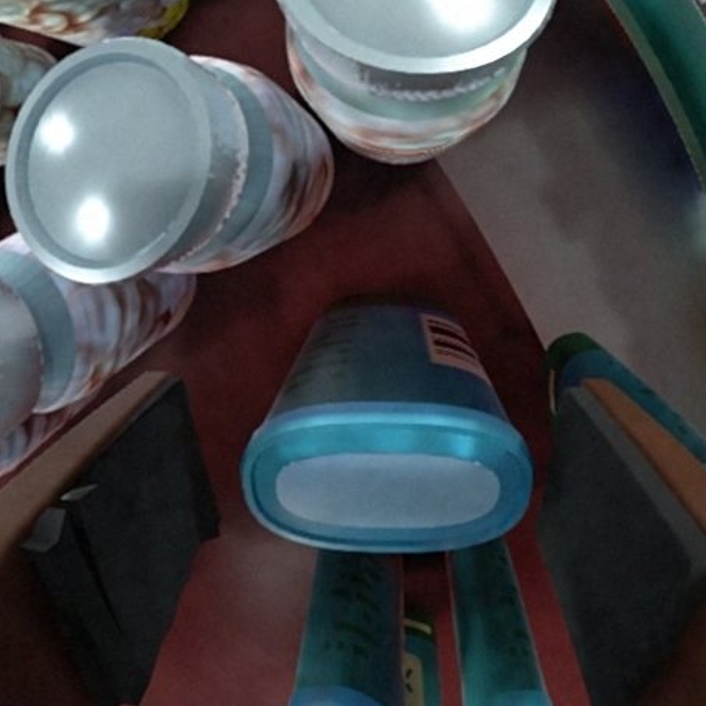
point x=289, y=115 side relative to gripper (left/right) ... left
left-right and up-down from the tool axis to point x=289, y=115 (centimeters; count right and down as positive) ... -1.3, -4.9
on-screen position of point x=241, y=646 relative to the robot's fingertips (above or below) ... below
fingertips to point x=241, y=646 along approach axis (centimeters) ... 7.2
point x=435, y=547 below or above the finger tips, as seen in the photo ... below
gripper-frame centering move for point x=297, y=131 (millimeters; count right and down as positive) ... -12, -46
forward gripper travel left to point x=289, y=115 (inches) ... 0.6
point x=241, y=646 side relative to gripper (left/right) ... left
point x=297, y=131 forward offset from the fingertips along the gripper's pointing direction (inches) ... 0.7
